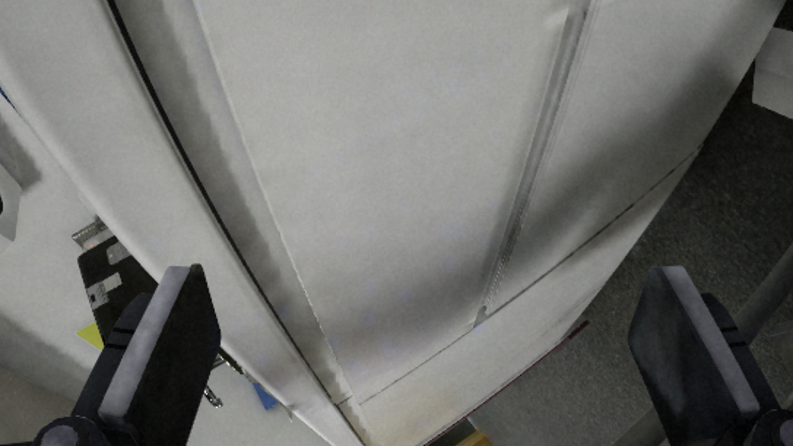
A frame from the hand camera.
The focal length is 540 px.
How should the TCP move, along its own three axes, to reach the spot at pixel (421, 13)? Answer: Right: 0.1 centimeters / up: 2.5 centimeters / forward: 11.8 centimeters
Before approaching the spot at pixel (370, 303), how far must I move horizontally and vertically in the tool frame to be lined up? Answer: Left: 3.2 centimeters / down: 20.3 centimeters
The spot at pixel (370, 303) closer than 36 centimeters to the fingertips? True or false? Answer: True
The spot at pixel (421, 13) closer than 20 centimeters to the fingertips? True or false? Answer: True
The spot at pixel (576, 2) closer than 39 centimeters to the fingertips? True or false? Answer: True
